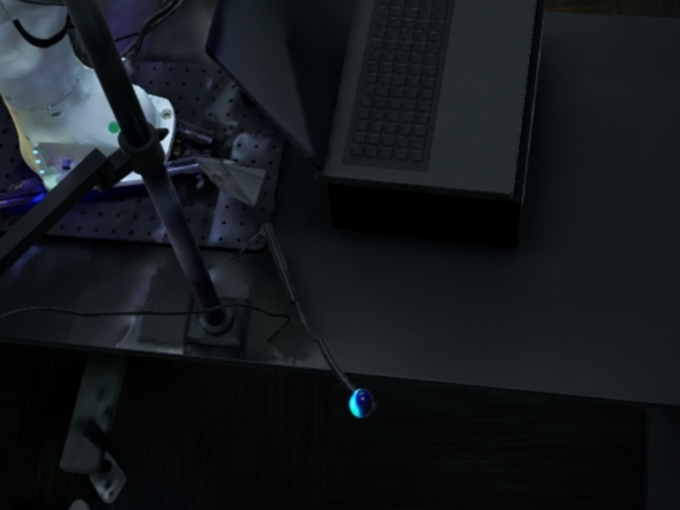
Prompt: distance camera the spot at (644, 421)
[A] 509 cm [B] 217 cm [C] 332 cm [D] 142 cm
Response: [B] 217 cm

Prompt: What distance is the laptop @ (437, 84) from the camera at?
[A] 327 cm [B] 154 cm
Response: [B] 154 cm

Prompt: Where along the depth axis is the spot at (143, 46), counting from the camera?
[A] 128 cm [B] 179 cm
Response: [B] 179 cm

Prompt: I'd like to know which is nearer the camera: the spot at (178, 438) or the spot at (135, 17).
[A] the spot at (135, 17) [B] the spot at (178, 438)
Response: [A] the spot at (135, 17)

